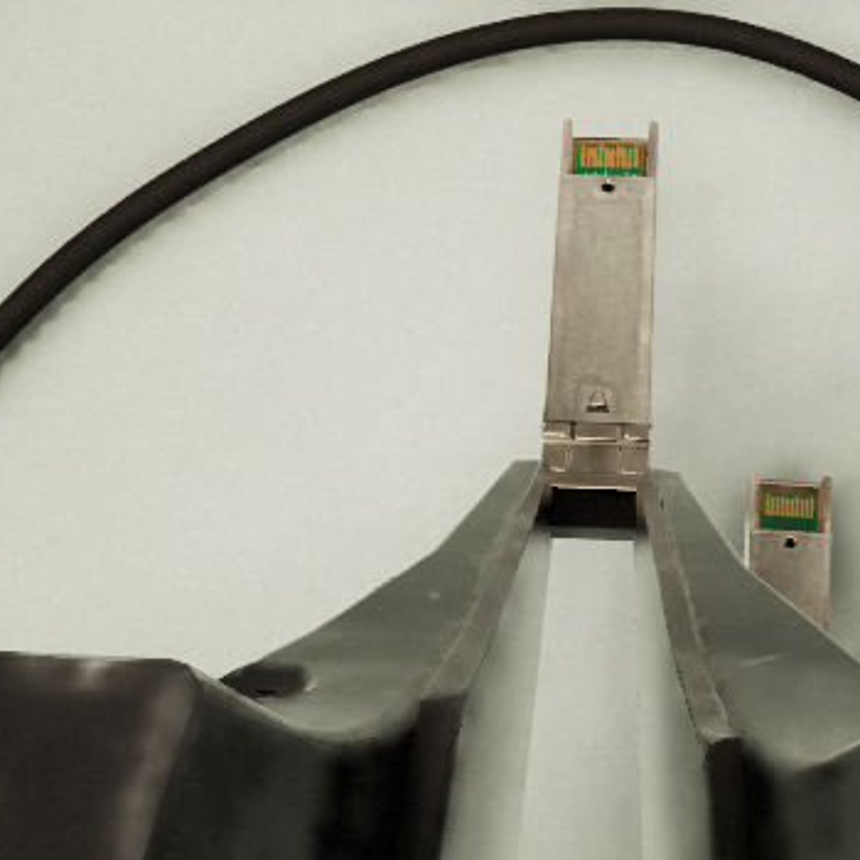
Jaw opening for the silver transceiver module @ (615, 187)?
Maybe 1.4 cm.
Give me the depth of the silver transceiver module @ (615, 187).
Estimated at 15.8 cm.
